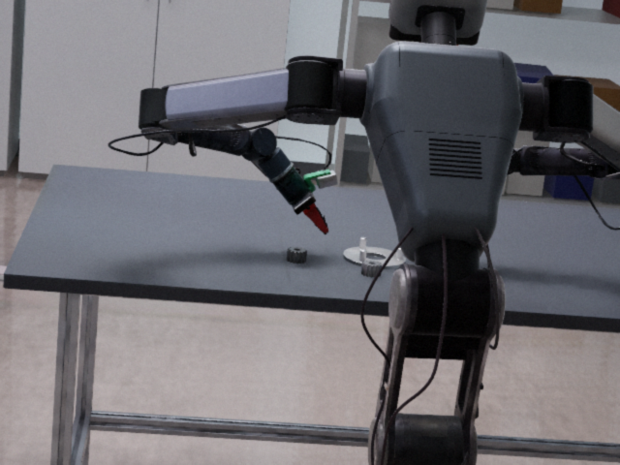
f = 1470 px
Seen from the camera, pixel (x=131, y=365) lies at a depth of 484 centimeters.
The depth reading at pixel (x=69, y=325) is 303 centimeters.
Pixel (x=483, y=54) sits 267 centimeters from the camera.
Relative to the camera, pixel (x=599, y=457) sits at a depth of 391 centimeters.
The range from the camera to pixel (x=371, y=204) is 364 centimeters.
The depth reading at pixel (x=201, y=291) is 290 centimeters.
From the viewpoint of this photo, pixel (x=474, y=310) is 251 centimeters away.
